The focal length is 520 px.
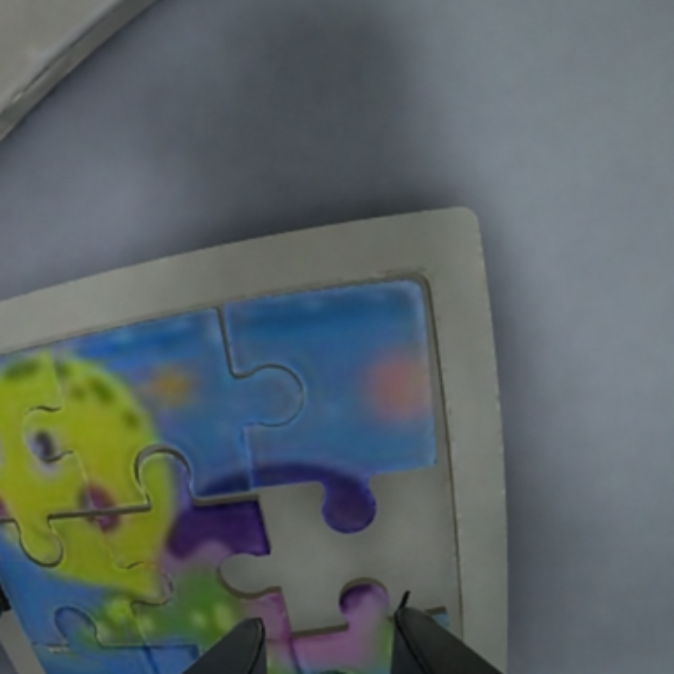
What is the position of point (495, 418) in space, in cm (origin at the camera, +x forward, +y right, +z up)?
(8.0, 2.5, -1.3)

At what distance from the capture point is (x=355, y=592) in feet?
0.273

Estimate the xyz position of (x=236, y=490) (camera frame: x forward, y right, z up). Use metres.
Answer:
(0.080, -0.016, -0.025)

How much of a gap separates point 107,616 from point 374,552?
0.053m

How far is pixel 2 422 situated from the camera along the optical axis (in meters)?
0.077

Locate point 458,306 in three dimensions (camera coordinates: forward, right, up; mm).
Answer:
(77, 18, 5)

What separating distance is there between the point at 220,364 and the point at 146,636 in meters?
0.057

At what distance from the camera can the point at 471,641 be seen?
0.282ft

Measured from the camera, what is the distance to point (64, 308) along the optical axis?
7.5 cm

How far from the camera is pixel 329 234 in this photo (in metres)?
0.075

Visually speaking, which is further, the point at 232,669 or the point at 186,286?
the point at 186,286

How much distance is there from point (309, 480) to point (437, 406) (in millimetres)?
23

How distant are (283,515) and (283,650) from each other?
1.13 inches

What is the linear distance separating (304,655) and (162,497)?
4.1cm

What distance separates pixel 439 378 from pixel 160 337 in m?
0.044

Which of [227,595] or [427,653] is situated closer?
[427,653]

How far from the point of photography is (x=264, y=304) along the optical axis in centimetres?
7.6

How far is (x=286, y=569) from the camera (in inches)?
3.34

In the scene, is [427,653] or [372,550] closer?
[427,653]

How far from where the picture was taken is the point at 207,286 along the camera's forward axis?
2.98 inches

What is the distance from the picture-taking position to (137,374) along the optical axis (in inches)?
3.03
